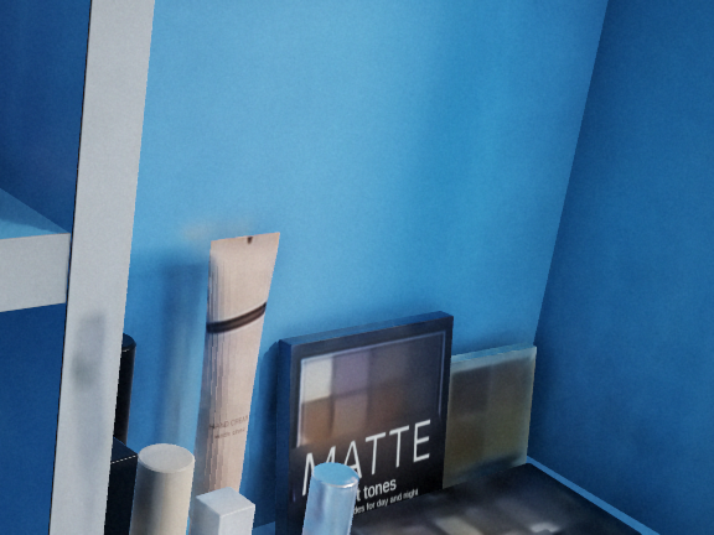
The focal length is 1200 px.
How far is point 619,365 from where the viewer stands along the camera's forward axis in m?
0.586

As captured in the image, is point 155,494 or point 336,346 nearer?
point 155,494

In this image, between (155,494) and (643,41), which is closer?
(155,494)

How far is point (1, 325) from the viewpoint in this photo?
0.959 ft

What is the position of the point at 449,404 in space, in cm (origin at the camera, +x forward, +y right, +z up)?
(57.4, 4.4, -6.5)

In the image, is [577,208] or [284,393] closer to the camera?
[284,393]

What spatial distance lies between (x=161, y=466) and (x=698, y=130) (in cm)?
29.3

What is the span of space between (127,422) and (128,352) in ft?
0.094

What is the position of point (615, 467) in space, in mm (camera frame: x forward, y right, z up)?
(595, 128, -99)

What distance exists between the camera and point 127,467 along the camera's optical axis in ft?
1.180

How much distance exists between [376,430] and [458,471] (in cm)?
7.2

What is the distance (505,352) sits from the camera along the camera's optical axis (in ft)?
1.926

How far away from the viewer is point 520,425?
1.985 feet

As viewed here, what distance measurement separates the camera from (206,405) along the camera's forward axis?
0.449 m

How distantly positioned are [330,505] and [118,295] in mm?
183

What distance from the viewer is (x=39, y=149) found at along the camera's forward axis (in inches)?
10.58

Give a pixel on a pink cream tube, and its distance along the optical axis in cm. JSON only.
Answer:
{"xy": [233, 375], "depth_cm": 44.7}

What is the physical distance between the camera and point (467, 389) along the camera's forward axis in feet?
1.897
